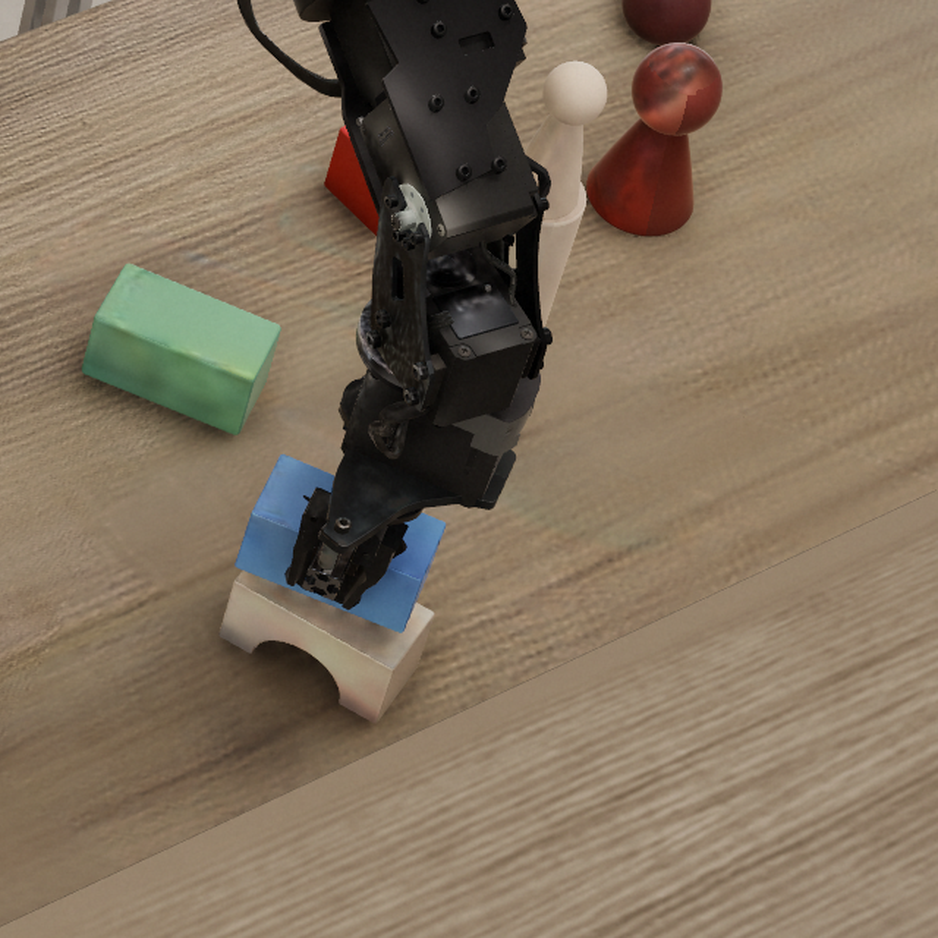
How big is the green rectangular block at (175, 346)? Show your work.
True size ≈ 6.3 cm
Opposite edges: (95, 313), (265, 383)
Apparent size = √((265 - 95)² + (383 - 313)²) = 184 px
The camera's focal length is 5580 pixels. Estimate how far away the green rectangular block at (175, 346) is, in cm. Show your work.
Distance = focal length · true size / apparent size = 5580 · 6.3 / 184 = 191.1 cm
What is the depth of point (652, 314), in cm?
194.9
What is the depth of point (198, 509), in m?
1.857
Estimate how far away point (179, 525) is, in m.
1.851
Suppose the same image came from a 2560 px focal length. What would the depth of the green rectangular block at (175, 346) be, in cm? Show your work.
Distance = focal length · true size / apparent size = 2560 · 6.3 / 184 = 87.7 cm
